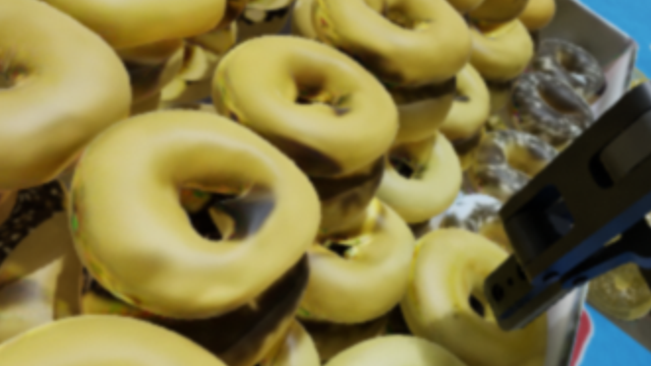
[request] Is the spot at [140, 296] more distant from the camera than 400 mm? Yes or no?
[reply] No
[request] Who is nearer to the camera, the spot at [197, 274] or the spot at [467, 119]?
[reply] The spot at [197, 274]
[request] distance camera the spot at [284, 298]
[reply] ~208 mm
